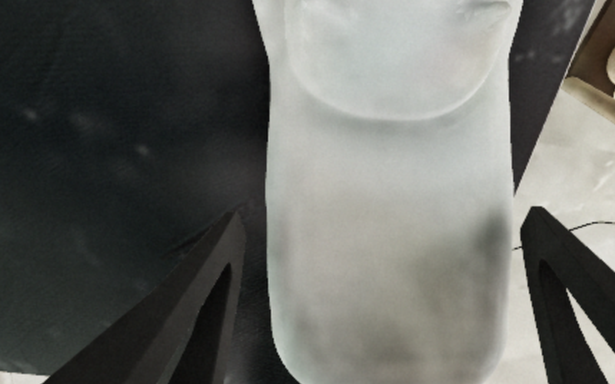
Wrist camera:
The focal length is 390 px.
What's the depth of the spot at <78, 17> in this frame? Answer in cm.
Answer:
15.4cm
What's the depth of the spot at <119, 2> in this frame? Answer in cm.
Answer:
14.8cm
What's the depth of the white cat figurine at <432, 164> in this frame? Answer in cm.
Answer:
11.7cm
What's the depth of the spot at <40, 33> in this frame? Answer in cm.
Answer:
15.9cm
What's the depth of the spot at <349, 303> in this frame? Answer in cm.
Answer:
12.2cm
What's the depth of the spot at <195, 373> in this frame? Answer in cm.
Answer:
11.4cm
